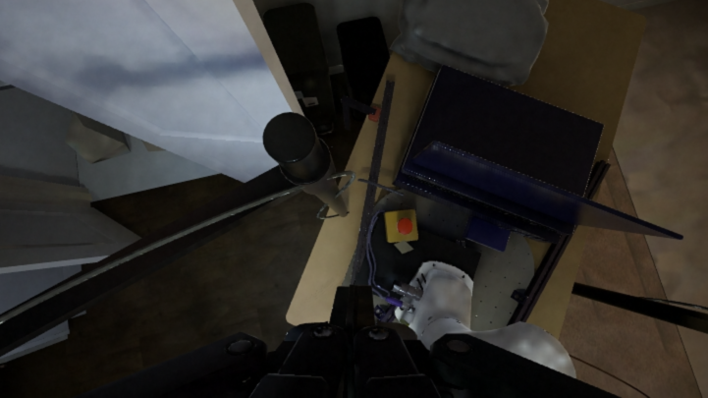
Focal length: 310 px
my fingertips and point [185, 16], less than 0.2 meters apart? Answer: No.
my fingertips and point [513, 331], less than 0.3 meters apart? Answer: No.
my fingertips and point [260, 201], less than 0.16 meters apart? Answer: Yes.
